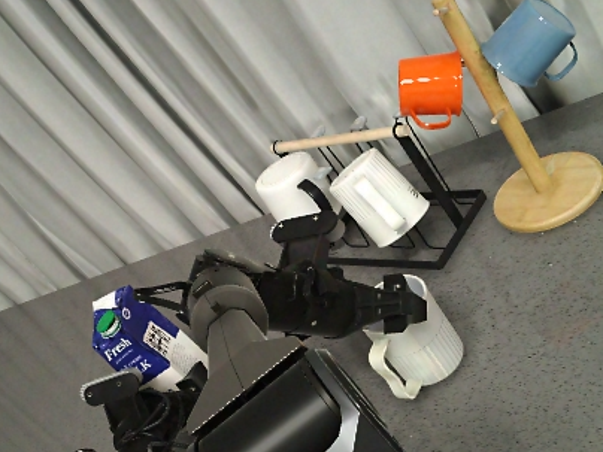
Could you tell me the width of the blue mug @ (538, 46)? ~3.5 inches.
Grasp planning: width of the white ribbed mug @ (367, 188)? ~3.0 inches.
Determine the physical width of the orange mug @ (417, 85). ~2.6 inches.
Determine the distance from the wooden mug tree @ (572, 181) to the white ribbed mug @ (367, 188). ~9.7 inches.
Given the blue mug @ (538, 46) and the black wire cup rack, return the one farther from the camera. The black wire cup rack.
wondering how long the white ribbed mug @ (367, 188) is ~4.3 inches.
